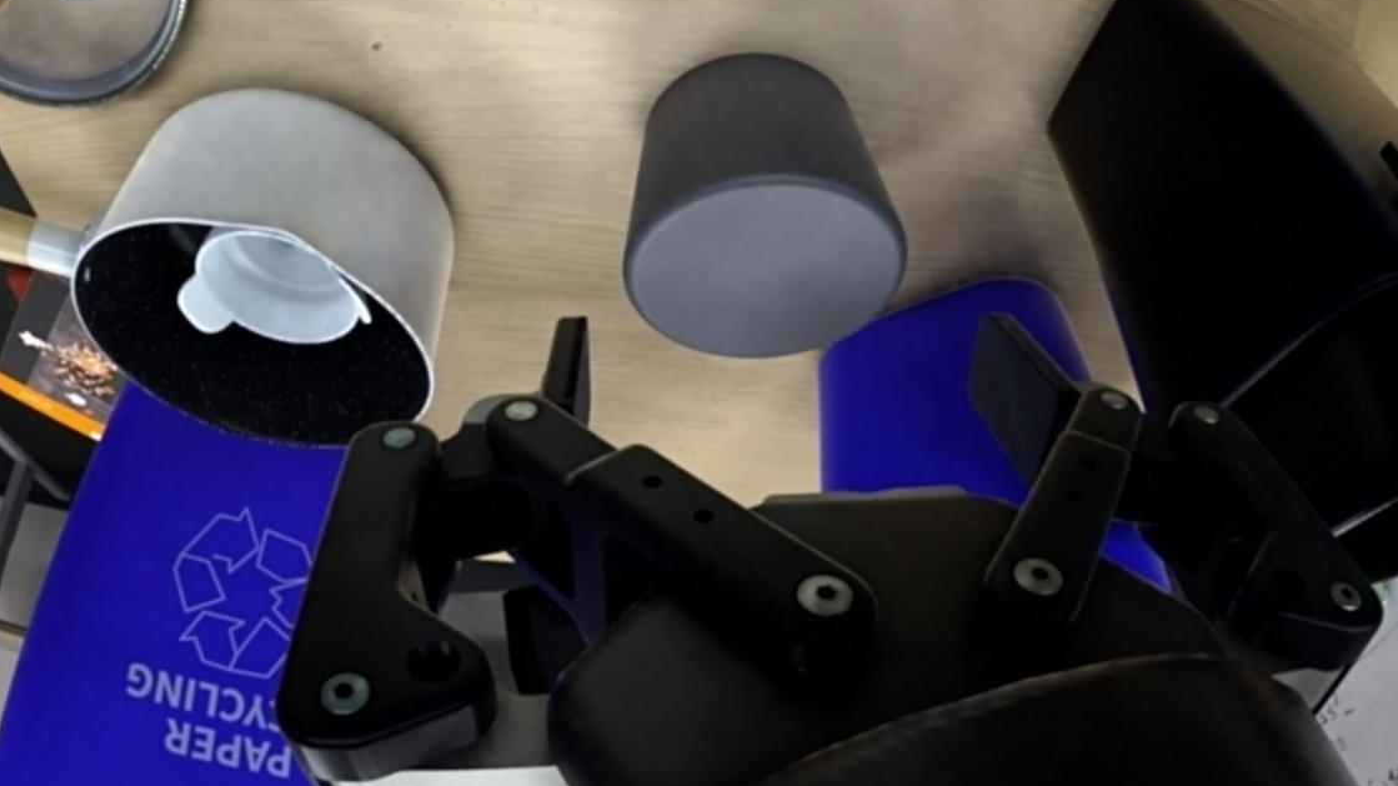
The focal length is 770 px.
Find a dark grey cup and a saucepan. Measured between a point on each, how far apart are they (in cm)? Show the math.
Dark grey cup: at (752, 265), depth ~ 25.5 cm
Saucepan: at (386, 251), depth ~ 27.3 cm
Gap across the image ~ 13.2 cm
Depth gap = 27.3 - 25.5 = 1.8 cm
Straight-line distance = sqrt(gap across the image**2 + depth gap**2) = sqrt(13.2**2 + 1.8**2) = 13.3 cm
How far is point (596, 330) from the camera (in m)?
0.417
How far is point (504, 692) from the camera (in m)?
0.079
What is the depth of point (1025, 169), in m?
0.317
